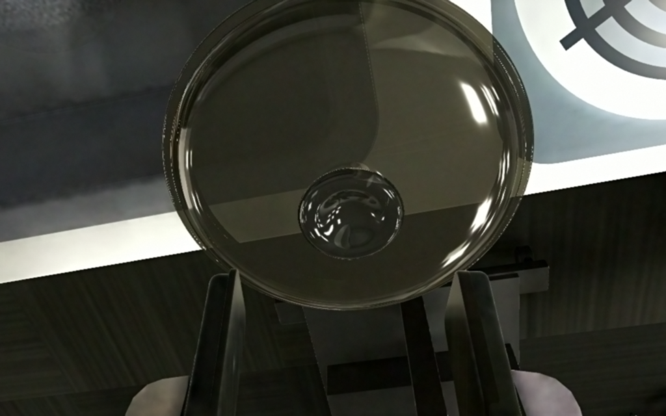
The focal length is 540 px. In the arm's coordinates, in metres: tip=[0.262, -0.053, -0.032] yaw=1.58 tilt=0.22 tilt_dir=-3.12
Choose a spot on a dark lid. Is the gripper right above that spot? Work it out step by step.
Dark lid: pixel (274, 153)
Going straight down, the gripper lands at: (345, 236)
Offset right in the image ~ -0.022 m
Offset up in the image ~ 0.020 m
Image right, in the arm's axes = (cos(yaw), sin(yaw)) = (cos(1.58), sin(1.58)) = (-0.009, 1.000)
Image up, in the arm's axes = (-sin(yaw), cos(yaw)) = (-1.000, -0.009)
Move = offset right * image right + offset up * image up = -0.022 * (-0.009, 1.000) + 0.020 * (-1.000, -0.009) = (-0.020, -0.022) m
New position = tip + move = (0.262, -0.053) + (-0.020, -0.022) = (0.242, -0.075) m
Distance to move = sqrt((-0.020)**2 + (-0.022)**2) = 0.030 m
Lined up (within 0.02 m)? 0.030 >= 0.02, so no
